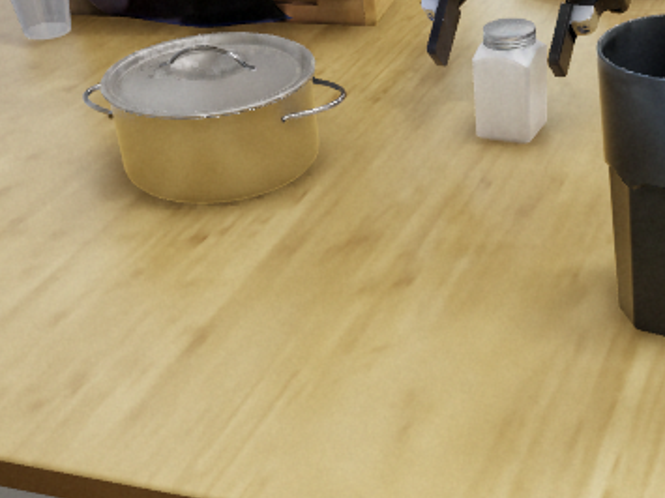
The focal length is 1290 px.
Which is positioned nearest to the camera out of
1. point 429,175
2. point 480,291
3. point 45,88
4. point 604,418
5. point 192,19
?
point 604,418

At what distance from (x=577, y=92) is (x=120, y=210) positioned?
29.8cm

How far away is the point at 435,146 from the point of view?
0.776 metres

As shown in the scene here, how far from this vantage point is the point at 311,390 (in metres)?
0.573

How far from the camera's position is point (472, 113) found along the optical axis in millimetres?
813

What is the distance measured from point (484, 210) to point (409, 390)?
167 mm

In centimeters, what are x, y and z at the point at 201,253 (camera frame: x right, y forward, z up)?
(-6.8, 69.0, -0.3)

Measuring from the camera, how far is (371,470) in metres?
0.520

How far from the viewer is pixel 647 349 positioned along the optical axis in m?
0.572

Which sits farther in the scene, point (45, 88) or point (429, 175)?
point (45, 88)

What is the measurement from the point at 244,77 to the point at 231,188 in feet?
0.204

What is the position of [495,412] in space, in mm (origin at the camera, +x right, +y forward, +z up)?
(69, 544, -70)

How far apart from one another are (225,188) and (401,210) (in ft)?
0.323

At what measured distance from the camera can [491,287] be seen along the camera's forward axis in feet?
2.073

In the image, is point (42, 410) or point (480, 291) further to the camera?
point (480, 291)

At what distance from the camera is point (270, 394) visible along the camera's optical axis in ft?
1.882

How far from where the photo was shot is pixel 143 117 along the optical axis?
2.352 ft
